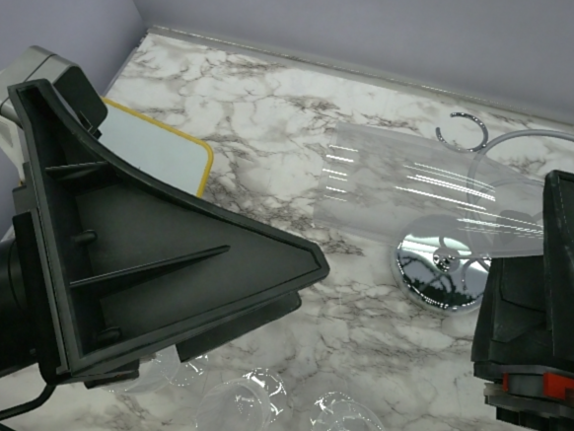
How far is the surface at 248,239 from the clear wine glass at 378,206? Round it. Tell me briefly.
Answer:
It comes to 6 cm.
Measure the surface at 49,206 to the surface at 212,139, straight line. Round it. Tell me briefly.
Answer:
Estimated: 54 cm.
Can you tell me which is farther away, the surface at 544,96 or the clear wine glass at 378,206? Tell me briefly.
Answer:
The surface at 544,96 is more distant.
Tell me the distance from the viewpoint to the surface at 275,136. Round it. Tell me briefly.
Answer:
Looks like 62 cm.
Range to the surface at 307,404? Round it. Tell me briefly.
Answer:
About 45 cm.
